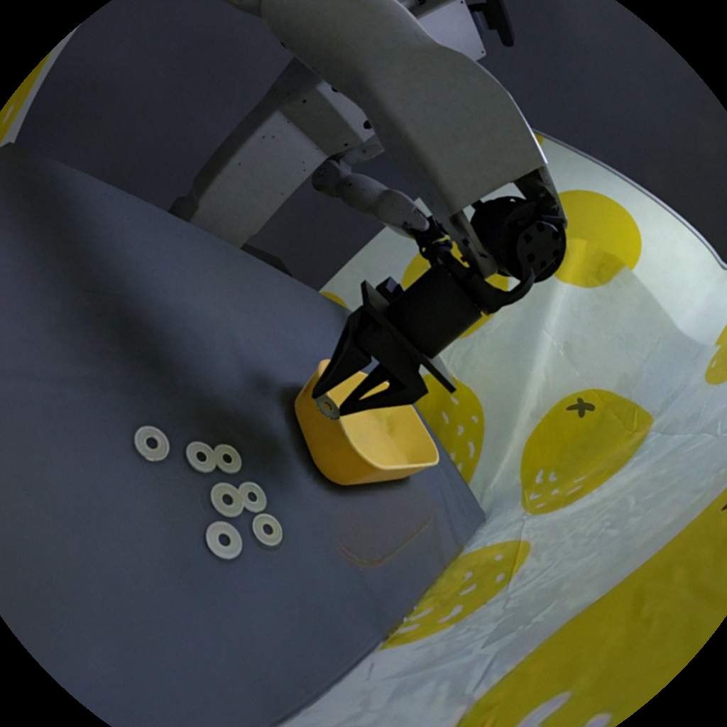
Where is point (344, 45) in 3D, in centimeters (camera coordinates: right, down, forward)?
(-1.3, -22.6, 13.2)

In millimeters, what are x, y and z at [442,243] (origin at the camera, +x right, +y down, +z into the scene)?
(173, -263, 616)

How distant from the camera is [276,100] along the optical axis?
1.506 ft

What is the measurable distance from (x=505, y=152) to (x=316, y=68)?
0.541ft

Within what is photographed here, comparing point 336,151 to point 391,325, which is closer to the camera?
point 391,325

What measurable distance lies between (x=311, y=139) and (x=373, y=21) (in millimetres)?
509

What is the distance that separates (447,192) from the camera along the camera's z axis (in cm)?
17.2

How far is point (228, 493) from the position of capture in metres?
0.228

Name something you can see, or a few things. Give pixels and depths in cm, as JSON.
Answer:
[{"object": "washer", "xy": [194, 461], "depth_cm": 22.2}]

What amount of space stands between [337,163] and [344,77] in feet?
2.515

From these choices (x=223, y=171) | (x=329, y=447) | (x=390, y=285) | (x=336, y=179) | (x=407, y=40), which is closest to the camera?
(x=407, y=40)

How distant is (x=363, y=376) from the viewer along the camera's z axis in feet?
1.548

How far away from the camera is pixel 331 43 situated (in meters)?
0.133

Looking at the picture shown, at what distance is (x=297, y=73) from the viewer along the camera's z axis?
45.3cm

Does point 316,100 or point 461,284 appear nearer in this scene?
point 461,284

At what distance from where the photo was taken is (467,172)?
0.163m

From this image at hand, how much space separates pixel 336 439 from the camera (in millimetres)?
325

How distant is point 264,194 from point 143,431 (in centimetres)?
60.2
